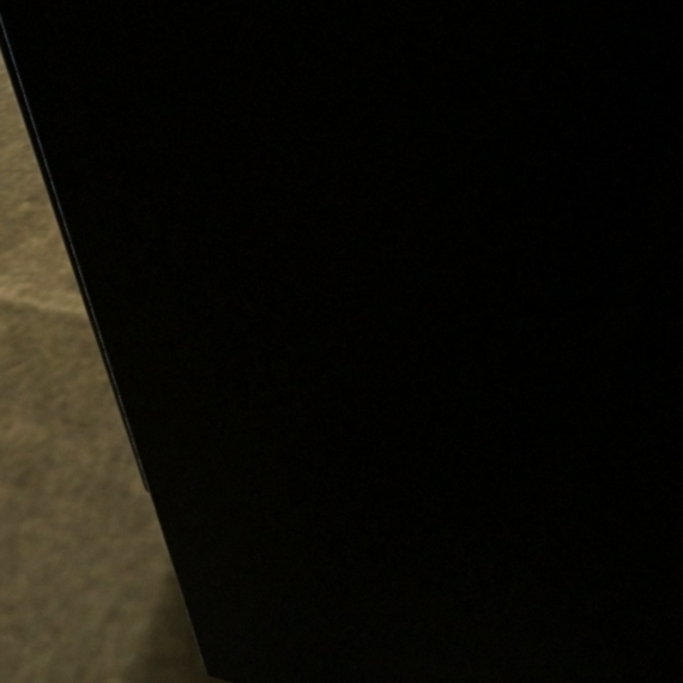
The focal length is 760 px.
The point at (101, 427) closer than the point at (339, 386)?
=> no
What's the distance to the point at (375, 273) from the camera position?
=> about 0.068 meters
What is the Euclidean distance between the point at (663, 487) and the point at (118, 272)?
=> about 0.059 meters
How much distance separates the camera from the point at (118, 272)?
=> about 0.077 meters
